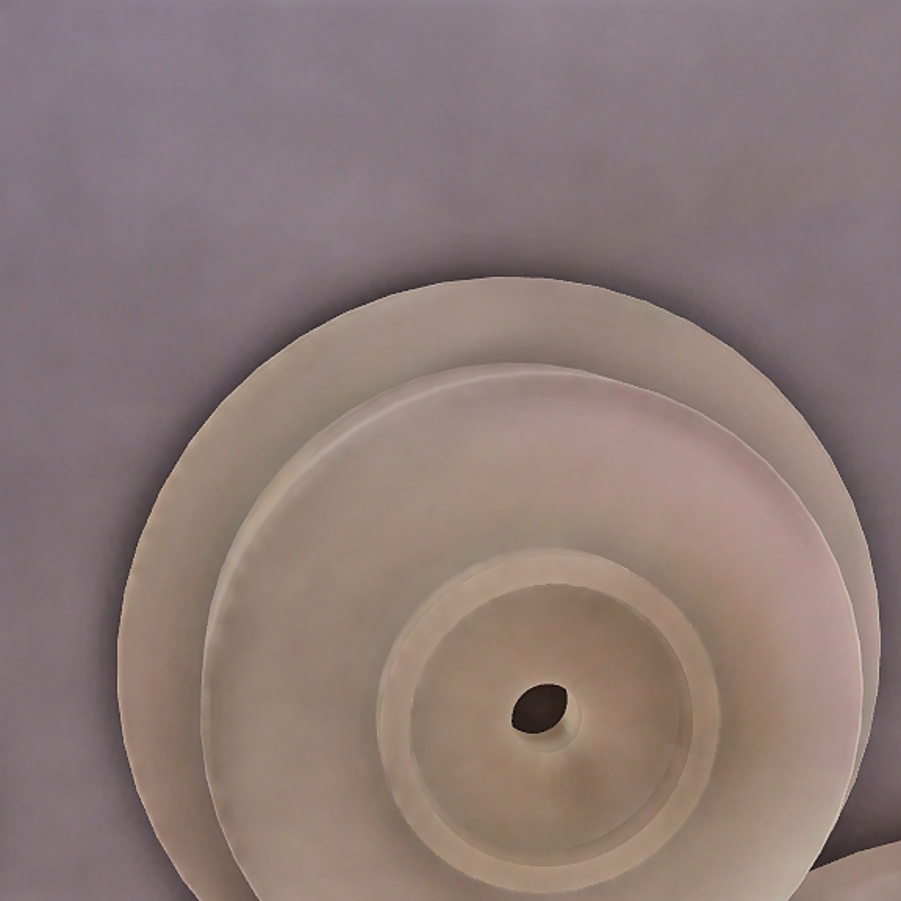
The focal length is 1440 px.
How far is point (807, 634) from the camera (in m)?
0.120
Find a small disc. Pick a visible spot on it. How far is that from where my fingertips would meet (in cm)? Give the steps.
Where the fingertips would meet: at (550, 821), depth ~ 10.8 cm
Small disc: at (538, 542), depth ~ 11.7 cm
Ahead = object depth - fingertip depth = 11.7 - 10.8 = 0.9 cm
Right of the fingertips ~ 0.0 cm
Down from the fingertips ~ -2.1 cm
Total distance = sqrt(ahead**2 + right**2 + down**2) = sqrt(0.9**2 + 0.0**2 + (-2.1)**2) = 2.3 cm
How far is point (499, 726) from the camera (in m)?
0.116
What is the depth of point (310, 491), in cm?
11.4
